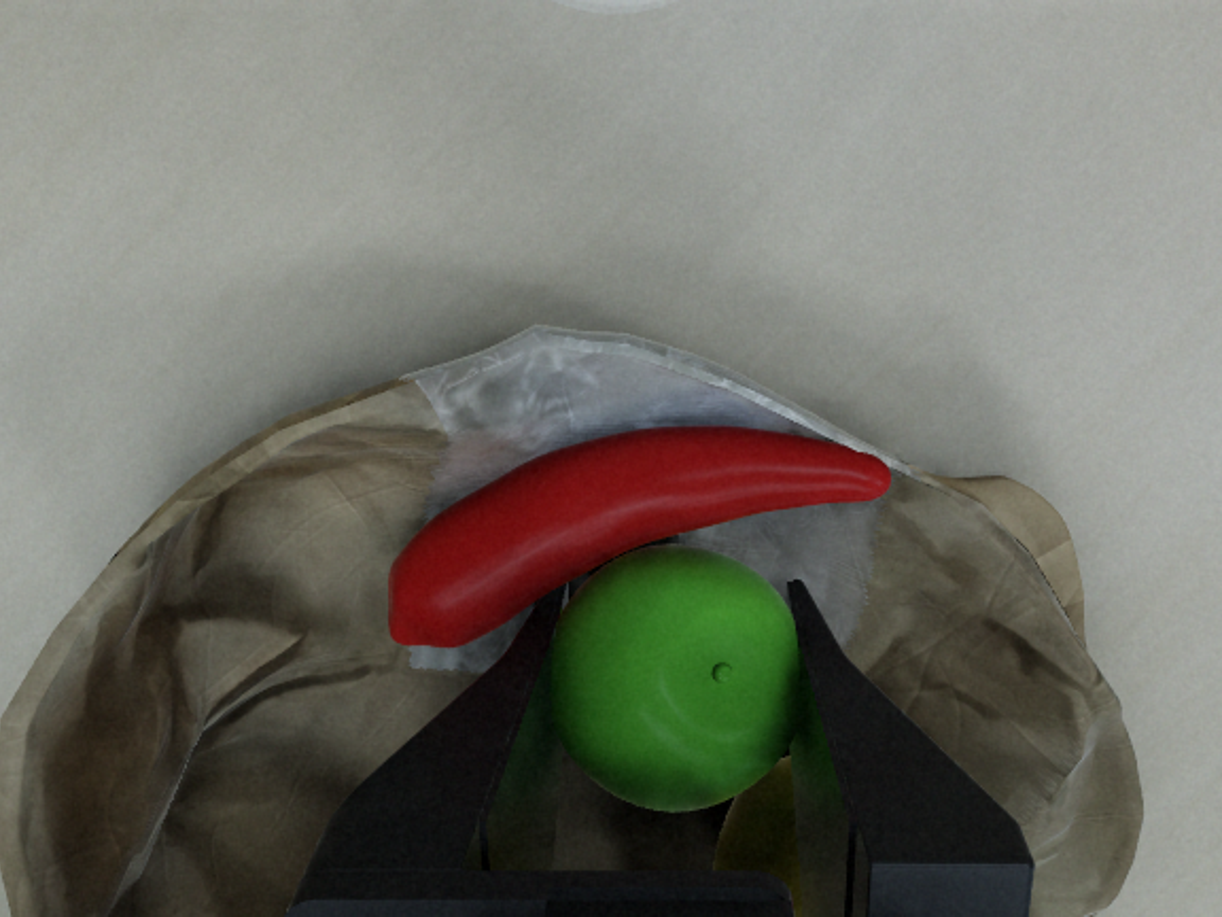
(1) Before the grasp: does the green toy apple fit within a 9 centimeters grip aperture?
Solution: yes
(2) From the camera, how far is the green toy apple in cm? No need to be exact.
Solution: 19
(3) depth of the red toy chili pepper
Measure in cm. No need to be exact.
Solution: 20
